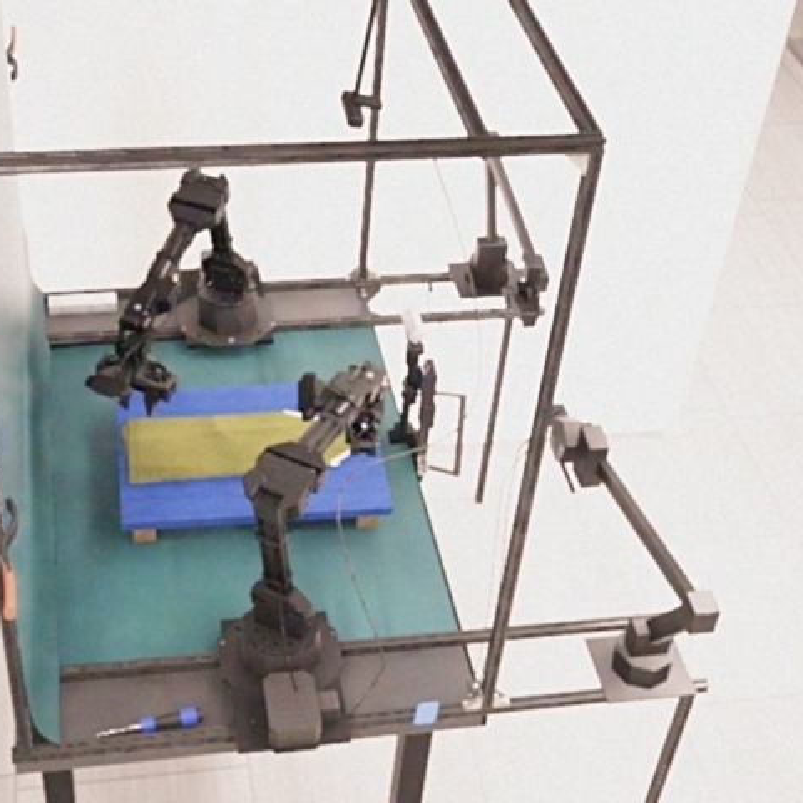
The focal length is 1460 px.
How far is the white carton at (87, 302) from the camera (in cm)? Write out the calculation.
True span ≈ 14.2 cm
Edge pixels: (48, 305), (115, 301)
Apparent span = √((115 - 48)² + (305 - 301)²) = 67 px
Distance = focal length × true span / apparent span = 1460 × 14.2 / 67 = 309.4 cm
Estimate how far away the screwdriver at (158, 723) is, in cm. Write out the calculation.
True span ≈ 17.3 cm
Edge pixels: (97, 735), (204, 714)
Apparent span = √((204 - 97)² + (735 - 714)²) = 109 px
Distance = focal length × true span / apparent span = 1460 × 17.3 / 109 = 231.7 cm
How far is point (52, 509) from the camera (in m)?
2.722
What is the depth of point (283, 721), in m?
2.305
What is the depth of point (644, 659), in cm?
245.1
